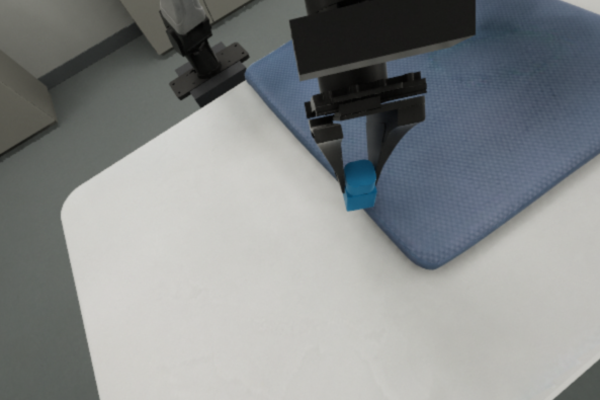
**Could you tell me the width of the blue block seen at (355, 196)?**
About 29mm.

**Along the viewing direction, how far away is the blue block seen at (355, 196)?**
About 285mm.

